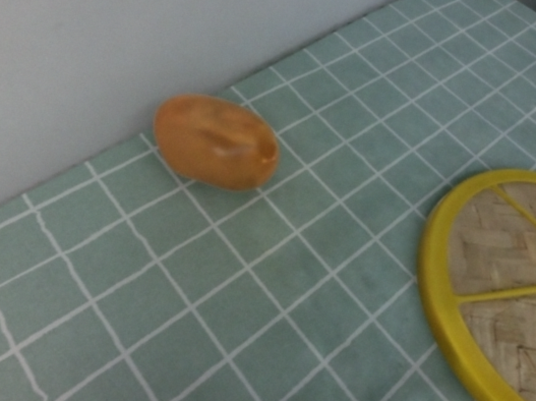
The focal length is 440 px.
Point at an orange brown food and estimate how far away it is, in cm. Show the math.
Location: (239, 135)
Edges: (153, 121), (278, 162)
Span in the image = sqrt((278 - 153)**2 + (162 - 121)**2) = 132 px
True span ~ 9.1 cm
Distance = focal length * true span / span in the image = 440 * 9.1 / 132 = 30.3 cm
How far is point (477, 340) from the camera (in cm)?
28.5
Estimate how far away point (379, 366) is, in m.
0.282
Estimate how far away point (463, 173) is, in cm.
38.3
